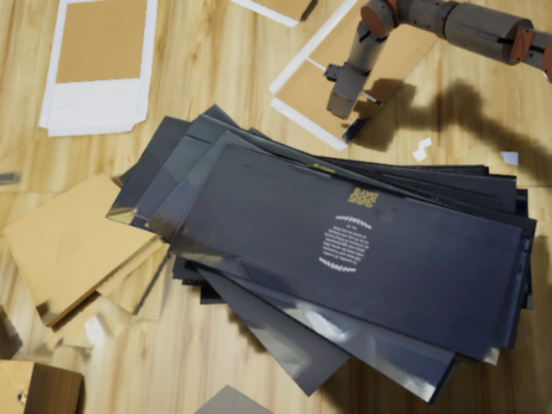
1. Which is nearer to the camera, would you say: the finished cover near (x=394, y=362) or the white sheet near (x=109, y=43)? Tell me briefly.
The finished cover is nearer.
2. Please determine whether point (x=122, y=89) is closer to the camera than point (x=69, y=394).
no
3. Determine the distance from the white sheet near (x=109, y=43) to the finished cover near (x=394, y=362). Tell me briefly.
About 99.1cm.
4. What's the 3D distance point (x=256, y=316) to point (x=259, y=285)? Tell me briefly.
Straight line: 4.1cm.
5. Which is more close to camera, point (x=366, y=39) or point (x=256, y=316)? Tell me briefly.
Should be point (x=256, y=316).
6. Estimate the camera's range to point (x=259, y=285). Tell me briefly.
Point (x=259, y=285) sits about 82.4cm away.
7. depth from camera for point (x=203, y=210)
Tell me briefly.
About 88.1cm from the camera.
